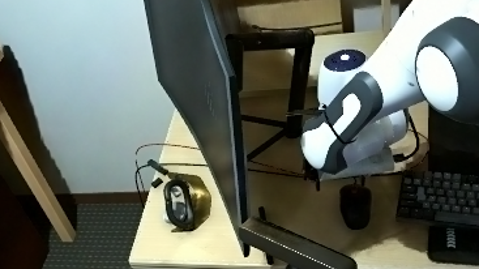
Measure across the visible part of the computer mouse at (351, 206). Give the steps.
Physical span ≈ 6.6 cm
Edges: (339, 206), (371, 206)
Span in the image = 371 - 339 = 32 px
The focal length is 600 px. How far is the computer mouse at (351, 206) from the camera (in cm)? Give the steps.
Depth = focal length · physical span / span in the image = 600 · 6.6 / 32 = 123.8 cm
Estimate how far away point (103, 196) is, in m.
2.599
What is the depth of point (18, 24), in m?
2.016
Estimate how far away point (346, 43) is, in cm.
171.1
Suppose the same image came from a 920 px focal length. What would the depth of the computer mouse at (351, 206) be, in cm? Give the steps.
Depth = focal length · physical span / span in the image = 920 · 6.6 / 32 = 189.8 cm
